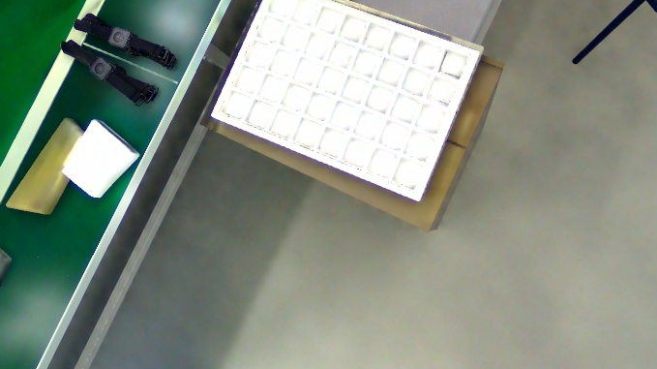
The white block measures 12.3 cm across.
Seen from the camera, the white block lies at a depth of 91.6 cm.
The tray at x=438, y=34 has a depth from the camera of 98.4 cm.
